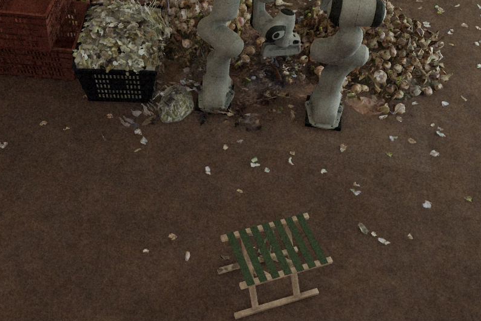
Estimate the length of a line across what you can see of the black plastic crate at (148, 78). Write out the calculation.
Real size ≈ 36.1 cm
Edge pixels: (77, 78), (155, 84)
Size in the image = √((155 - 77)² + (84 - 78)²) = 78 px
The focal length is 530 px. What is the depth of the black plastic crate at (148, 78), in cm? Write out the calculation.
Distance = focal length · real size / size in the image = 530 · 36.1 / 78 = 245.3 cm
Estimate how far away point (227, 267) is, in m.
2.049
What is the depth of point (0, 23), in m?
2.359
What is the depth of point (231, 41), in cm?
232.4
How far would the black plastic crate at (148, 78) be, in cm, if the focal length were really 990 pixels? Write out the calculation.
Distance = focal length · real size / size in the image = 990 · 36.1 / 78 = 458.2 cm
